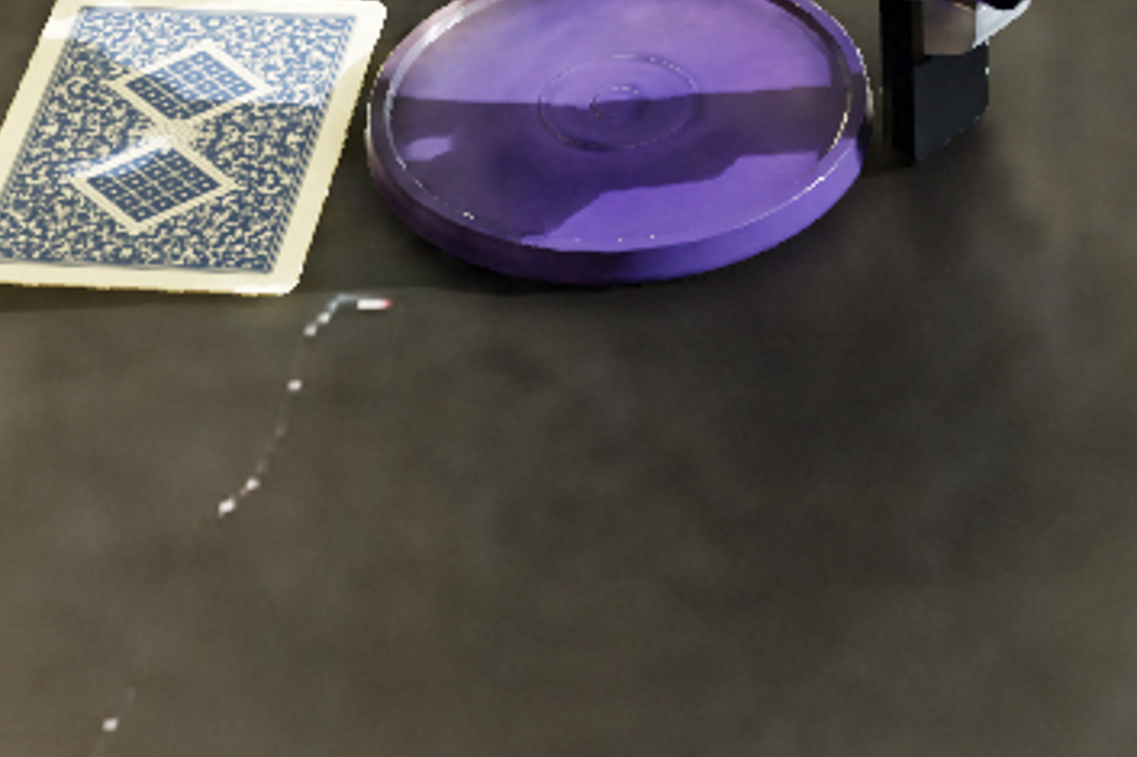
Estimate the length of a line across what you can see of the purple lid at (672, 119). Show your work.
Actual span ~ 9.0 cm
Endpoints: (367, 119), (872, 119)
Span in pixels = 872 - 367 = 505 px
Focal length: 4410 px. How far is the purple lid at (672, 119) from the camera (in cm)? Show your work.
Depth = focal length * actual span / span in pixels = 4410 * 9.0 / 505 = 78.6 cm
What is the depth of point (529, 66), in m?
0.801
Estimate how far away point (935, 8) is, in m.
0.759
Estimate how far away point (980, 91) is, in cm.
78.7
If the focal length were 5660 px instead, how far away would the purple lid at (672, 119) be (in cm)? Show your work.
Depth = focal length * actual span / span in pixels = 5660 * 9.0 / 505 = 100.9 cm
